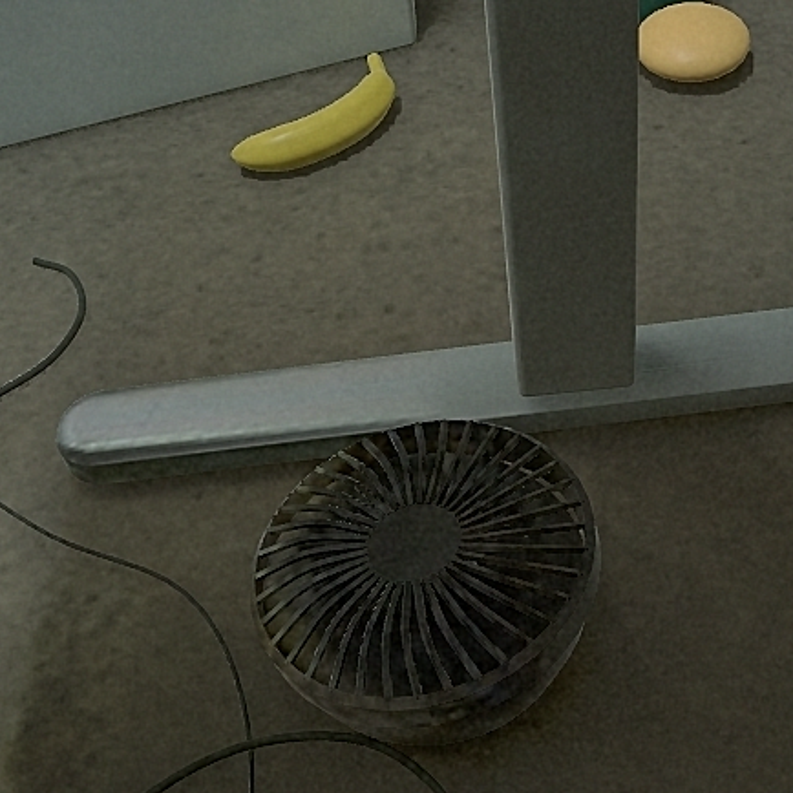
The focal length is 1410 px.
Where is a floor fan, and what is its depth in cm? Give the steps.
Position in the image: (426, 558)
Edges: (336, 719), (519, 431)
Size in pixels = √((519 − 336)² + (719 − 431)²) = 341 px
Physical size ≈ 20.7 cm
Depth = focal length × physical size / size in pixels = 1410 × 20.7 / 341 = 85.6 cm
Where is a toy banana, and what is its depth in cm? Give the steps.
Position in the image: (353, 108)
Edges: (256, 171), (390, 79)
Size in pixels = √((390 − 256)² + (171 − 79)²) = 163 px
Physical size ≈ 14.3 cm
Depth = focal length × physical size / size in pixels = 1410 × 14.3 / 163 = 123.7 cm
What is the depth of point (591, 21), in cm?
73.6
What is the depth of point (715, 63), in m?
1.18
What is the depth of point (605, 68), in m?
0.76
